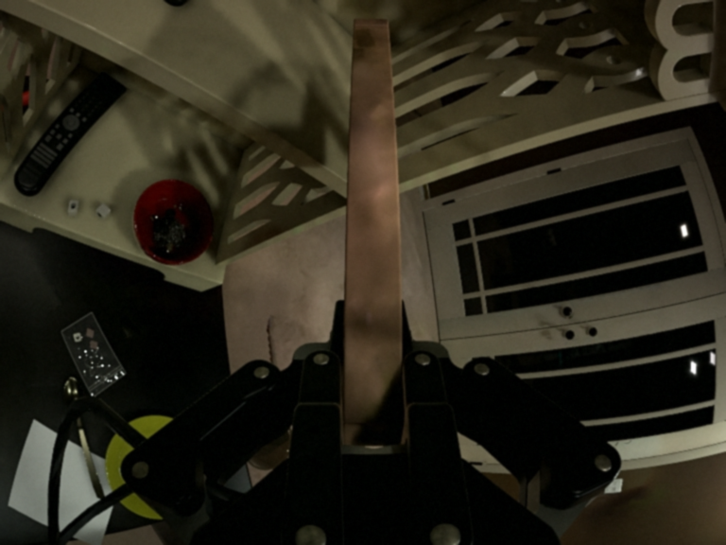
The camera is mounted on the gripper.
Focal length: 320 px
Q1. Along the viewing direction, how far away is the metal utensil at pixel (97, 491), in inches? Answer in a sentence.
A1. The metal utensil at pixel (97, 491) sits 11.4 inches from the camera.

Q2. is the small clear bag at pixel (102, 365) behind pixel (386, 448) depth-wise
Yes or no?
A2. Yes

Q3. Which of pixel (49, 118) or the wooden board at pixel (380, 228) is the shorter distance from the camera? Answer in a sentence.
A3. Comparing pixel (49, 118) and the wooden board at pixel (380, 228), the smaller distance from the camera belongs to the wooden board at pixel (380, 228).

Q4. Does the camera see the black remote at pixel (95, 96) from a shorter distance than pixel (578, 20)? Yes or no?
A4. No

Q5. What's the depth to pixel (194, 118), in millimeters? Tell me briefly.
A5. Pixel (194, 118) appears at a camera distance of 464 millimeters.

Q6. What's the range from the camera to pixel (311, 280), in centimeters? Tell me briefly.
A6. In camera coordinates, pixel (311, 280) has a depth of 137.5 centimeters.

